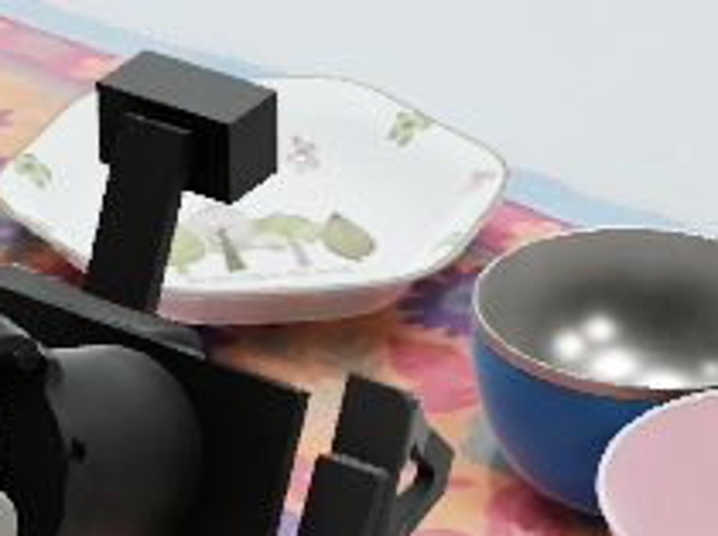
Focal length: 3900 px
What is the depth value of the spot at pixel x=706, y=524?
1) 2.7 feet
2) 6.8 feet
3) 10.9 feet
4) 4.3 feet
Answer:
4
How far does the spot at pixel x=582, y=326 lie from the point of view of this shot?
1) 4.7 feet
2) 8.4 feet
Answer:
1
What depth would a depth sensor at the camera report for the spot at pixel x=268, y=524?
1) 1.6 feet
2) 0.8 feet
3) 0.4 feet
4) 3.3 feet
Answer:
4
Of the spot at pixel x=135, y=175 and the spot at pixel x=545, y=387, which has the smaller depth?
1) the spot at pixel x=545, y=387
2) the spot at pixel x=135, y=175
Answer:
2
